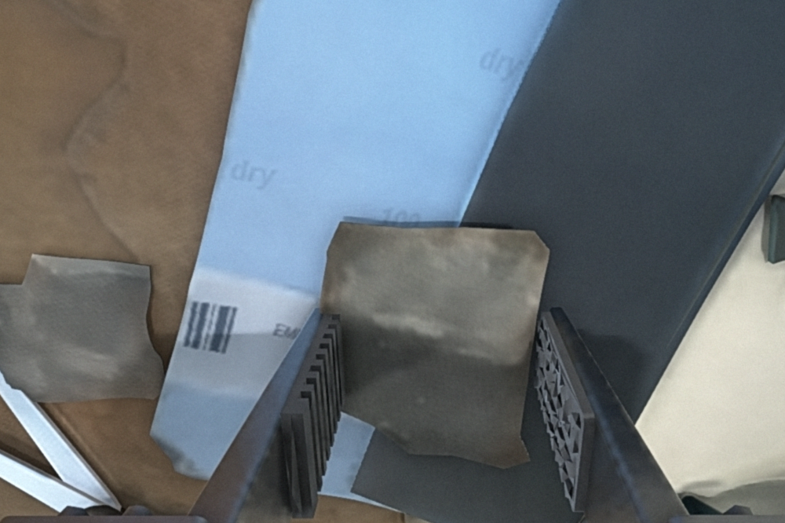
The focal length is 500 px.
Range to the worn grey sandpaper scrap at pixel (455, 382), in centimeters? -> 12.6 centimetres.
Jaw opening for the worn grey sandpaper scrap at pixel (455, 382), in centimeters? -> 4.7 centimetres.
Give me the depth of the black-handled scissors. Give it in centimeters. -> 16.0 centimetres.
